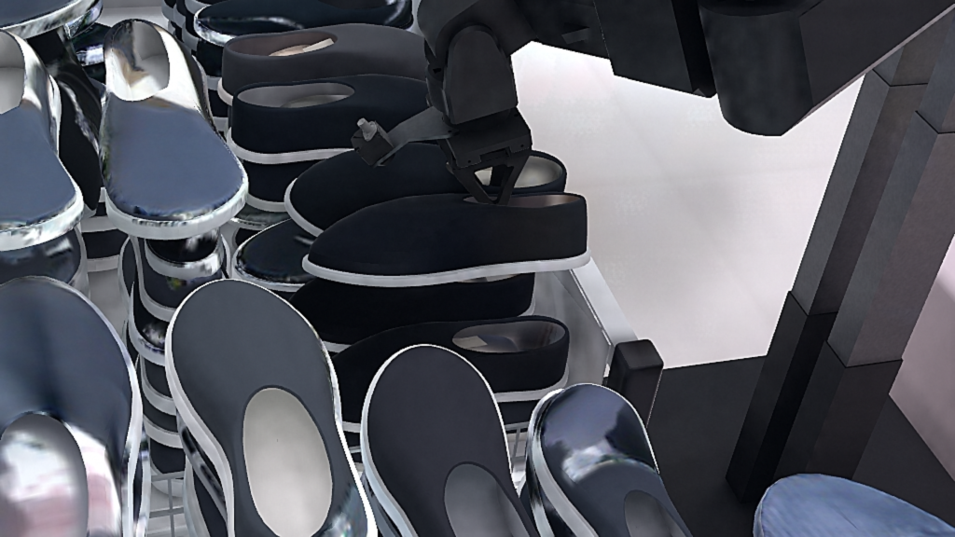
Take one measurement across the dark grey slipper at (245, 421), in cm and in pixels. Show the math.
Actual size ~ 8.9 cm
Edge pixels: (193, 436), (339, 396)
Apparent size = sqrt((339 - 193)**2 + (436 - 396)**2) = 151 px
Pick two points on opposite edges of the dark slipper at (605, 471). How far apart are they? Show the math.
Actual size ~ 8.2 cm
Edge pixels: (548, 497), (652, 451)
Apparent size = sqrt((652 - 548)**2 + (497 - 451)**2) = 114 px
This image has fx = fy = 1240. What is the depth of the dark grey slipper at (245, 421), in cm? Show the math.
Depth = focal length * actual size / apparent size = 1240 * 8.9 / 151 = 73.1 cm
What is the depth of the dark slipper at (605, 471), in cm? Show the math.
Depth = focal length * actual size / apparent size = 1240 * 8.2 / 114 = 89.2 cm
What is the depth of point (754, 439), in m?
1.689
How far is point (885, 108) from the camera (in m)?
1.351
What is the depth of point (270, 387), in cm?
70.1
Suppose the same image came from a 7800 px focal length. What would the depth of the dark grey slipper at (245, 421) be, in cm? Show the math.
Depth = focal length * actual size / apparent size = 7800 * 8.9 / 151 = 459.7 cm
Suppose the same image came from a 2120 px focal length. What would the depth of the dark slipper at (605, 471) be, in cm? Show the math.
Depth = focal length * actual size / apparent size = 2120 * 8.2 / 114 = 152.5 cm
